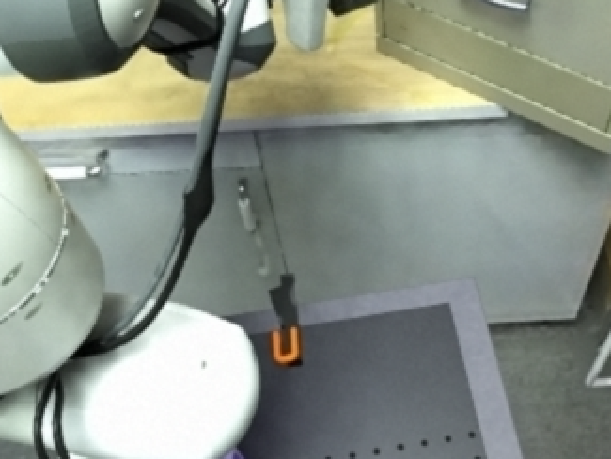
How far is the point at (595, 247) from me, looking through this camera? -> 1555 mm
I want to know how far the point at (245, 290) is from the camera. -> 1701 mm
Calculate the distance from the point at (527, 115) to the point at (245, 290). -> 760 mm
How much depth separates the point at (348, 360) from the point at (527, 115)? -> 190 mm
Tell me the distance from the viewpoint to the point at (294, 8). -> 806 mm
